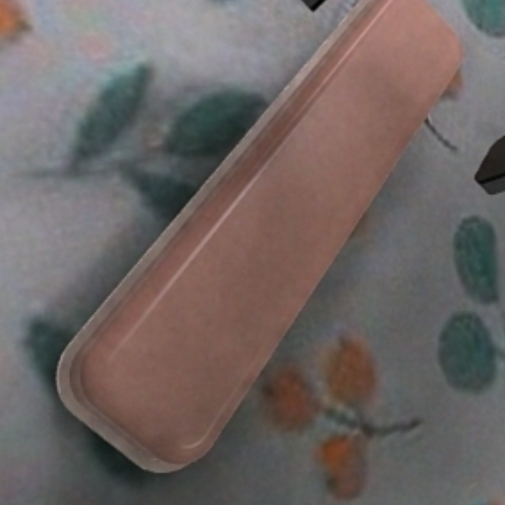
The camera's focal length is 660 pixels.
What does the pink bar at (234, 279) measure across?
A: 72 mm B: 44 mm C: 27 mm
B
